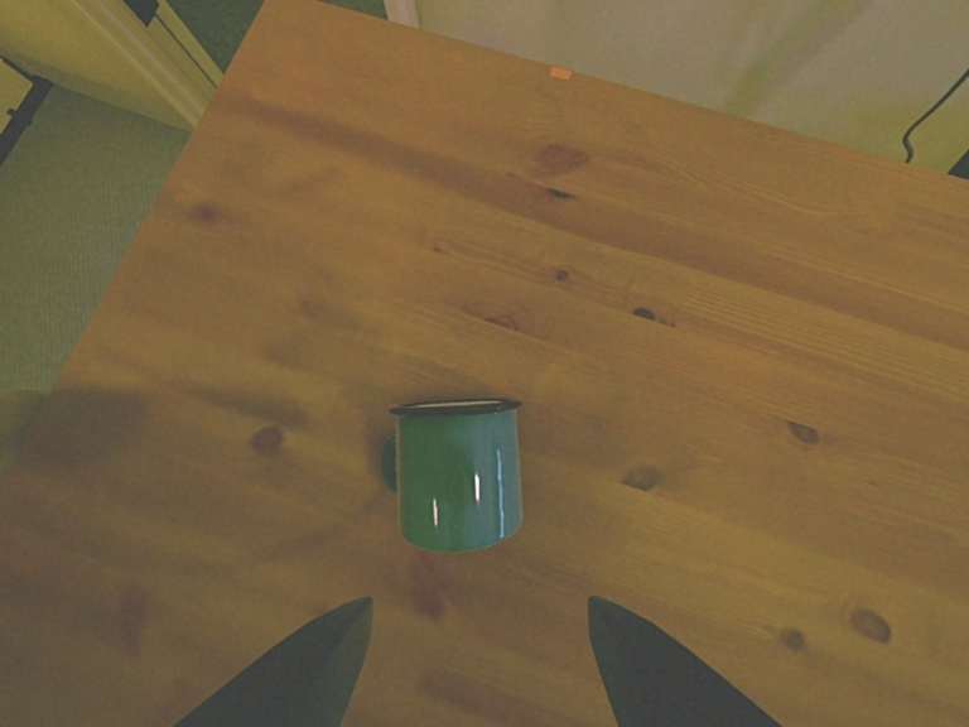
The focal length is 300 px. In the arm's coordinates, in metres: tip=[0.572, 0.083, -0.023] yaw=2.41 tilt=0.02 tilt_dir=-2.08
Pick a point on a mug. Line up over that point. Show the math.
Mug: pixel (452, 495)
Where the gripper would land: (482, 538)
Gap right in the picture ≈ -0.016 m
Gap up in the picture ≈ 0.023 m
Picture right, in the arm's axes = (cos(yaw), sin(yaw)) = (cos(2.41), sin(2.41)) = (-0.744, 0.668)
Picture up, in the arm's axes = (-sin(yaw), cos(yaw)) = (-0.668, -0.744)
Move = gap right × picture right + gap up × picture up = -0.016 × (-0.744, 0.668) + 0.023 × (-0.668, -0.744) = (-0.003, -0.028) m
New position = tip + move = (0.572, 0.083) + (-0.003, -0.028) = (0.569, 0.055) m
Distance to move = √((-0.003)² + (-0.028)²) = 0.028 m
Lined up to begin with (within 0.02 m)? 0.028 ≥ 0.02, so no
